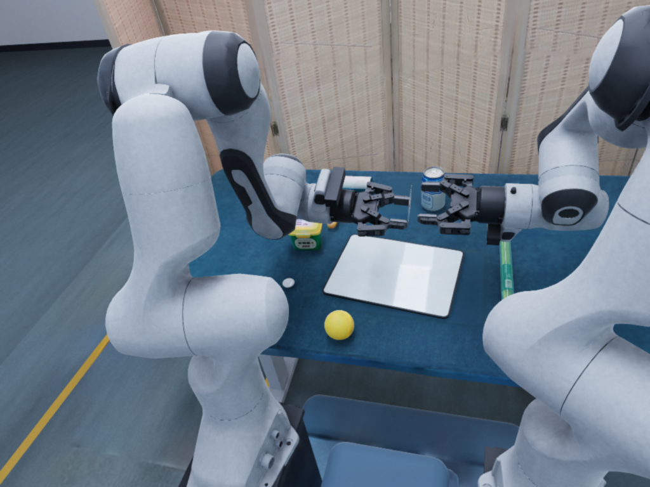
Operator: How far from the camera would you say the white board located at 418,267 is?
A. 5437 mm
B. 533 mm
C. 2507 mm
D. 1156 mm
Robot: D
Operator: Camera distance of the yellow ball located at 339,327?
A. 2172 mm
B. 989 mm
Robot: B
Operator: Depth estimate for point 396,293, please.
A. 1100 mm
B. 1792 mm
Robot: A
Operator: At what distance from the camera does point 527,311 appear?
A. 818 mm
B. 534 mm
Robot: B
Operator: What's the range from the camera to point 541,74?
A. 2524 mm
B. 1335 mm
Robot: B
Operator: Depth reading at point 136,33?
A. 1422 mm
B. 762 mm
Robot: A
